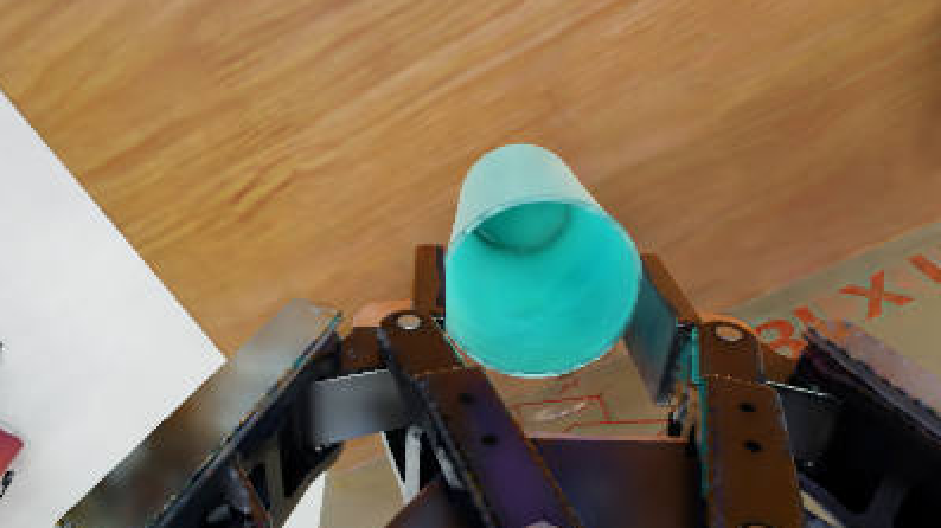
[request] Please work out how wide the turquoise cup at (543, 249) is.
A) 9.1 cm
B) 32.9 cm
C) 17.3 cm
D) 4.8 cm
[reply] D)
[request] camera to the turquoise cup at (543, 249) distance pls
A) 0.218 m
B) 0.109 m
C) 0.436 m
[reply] A)
